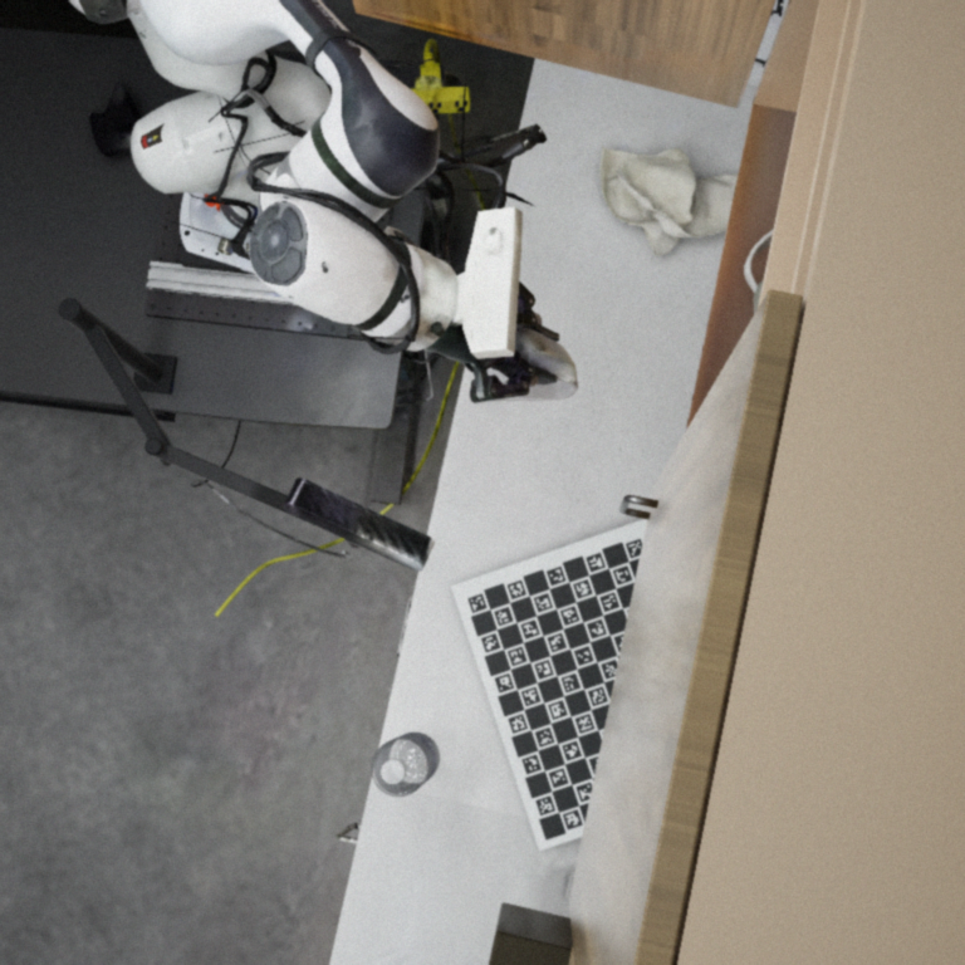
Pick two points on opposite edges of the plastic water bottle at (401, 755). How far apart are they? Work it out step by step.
True span ≈ 7.0 cm
Opposite edges: (393, 738), (418, 788)
Span in pixels = √((418 − 393)² + (788 − 738)²) = 56 px
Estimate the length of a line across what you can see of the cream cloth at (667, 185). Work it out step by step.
True span ≈ 15.3 cm
Opposite edges: (665, 253), (669, 148)
Span in pixels = √((669 − 665)² + (253 − 148)²) = 105 px
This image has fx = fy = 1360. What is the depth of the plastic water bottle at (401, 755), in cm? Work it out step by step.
Depth = focal length × true span ÷ span in pixels = 1360 × 7.0 ÷ 56 = 170.0 cm
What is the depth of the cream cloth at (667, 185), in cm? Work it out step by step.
Depth = focal length × true span ÷ span in pixels = 1360 × 15.3 ÷ 105 = 198.2 cm
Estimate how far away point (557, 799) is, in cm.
191.1
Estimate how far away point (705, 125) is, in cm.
204.9
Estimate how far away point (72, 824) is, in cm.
280.2
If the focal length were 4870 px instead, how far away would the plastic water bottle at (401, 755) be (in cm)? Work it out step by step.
Depth = focal length × true span ÷ span in pixels = 4870 × 7.0 ÷ 56 = 608.8 cm
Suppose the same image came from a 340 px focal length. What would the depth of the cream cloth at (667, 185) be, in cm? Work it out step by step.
Depth = focal length × true span ÷ span in pixels = 340 × 15.3 ÷ 105 = 49.5 cm
